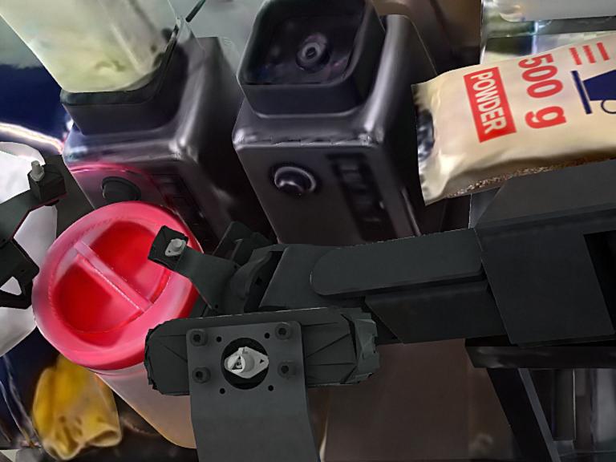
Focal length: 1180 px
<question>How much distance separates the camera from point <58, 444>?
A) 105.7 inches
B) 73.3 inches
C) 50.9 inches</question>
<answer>C</answer>
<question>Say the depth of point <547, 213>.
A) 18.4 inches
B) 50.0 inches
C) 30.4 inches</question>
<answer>C</answer>
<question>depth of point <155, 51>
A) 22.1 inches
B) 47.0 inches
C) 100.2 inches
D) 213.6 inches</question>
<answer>B</answer>
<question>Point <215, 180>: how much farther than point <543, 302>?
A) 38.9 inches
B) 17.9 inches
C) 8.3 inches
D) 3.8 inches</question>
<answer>B</answer>
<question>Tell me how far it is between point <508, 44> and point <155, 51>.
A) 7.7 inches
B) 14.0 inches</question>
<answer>B</answer>
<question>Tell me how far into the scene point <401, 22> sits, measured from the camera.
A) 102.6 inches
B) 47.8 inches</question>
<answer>B</answer>
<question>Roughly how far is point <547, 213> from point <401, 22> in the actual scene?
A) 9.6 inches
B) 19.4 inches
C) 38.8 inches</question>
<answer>B</answer>
